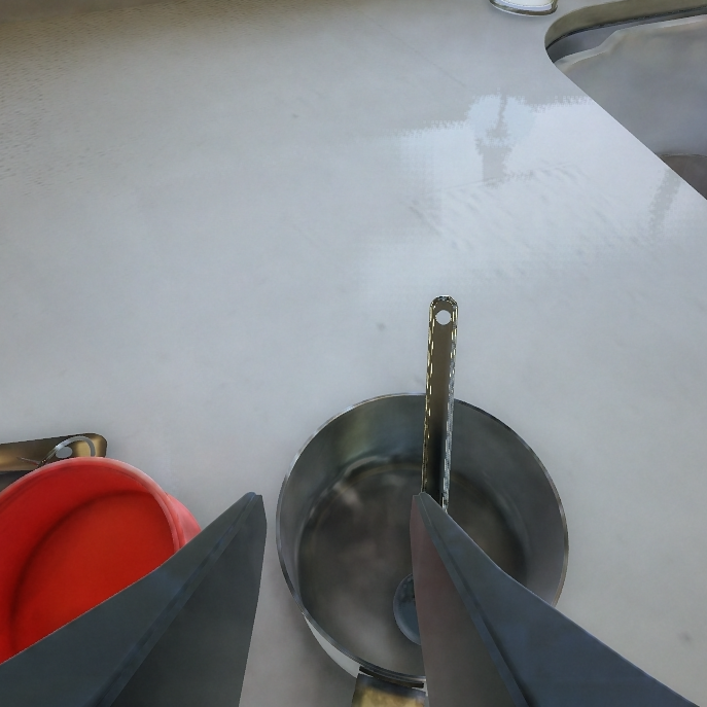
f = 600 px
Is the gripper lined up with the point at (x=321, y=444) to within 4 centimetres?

No.

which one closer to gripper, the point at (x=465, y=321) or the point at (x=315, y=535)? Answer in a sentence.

That's the point at (x=315, y=535).

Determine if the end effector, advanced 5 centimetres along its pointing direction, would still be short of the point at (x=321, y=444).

Yes.

